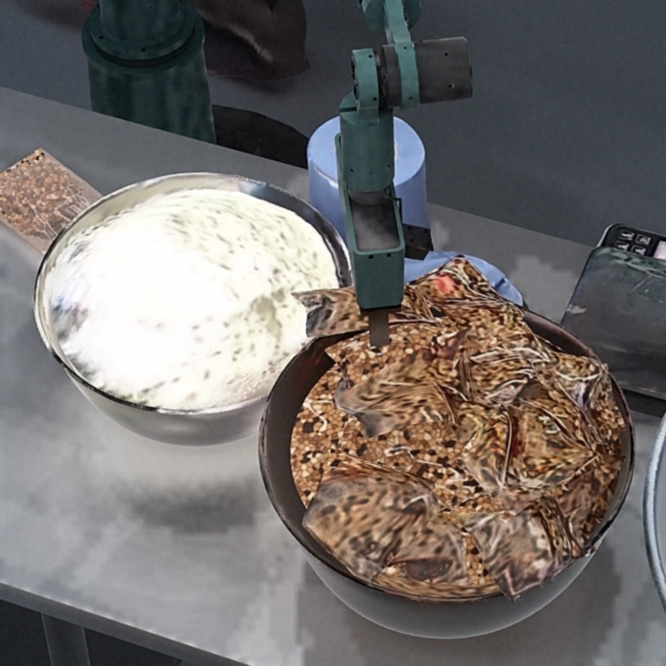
Q1. camera to point [411, 63] distance pls
Answer in meters. Leave out the unit.
A1. 2.09

Q2. camera to point [137, 290] distance pls
Answer in meters. Leave out the unit.
A2. 2.46

Q3. camera to point [655, 332] distance pls
Answer in meters. Leave out the unit.
A3. 2.54

Q4. camera to point [151, 110] distance pls
Answer in meters. Leave out the unit.
A4. 3.21

Q5. camera to point [302, 186] distance pls
Answer in meters. Leave out the unit.
A5. 2.76

Q6. camera to point [50, 345] distance pls
Answer in meters. Leave out the unit.
A6. 2.44

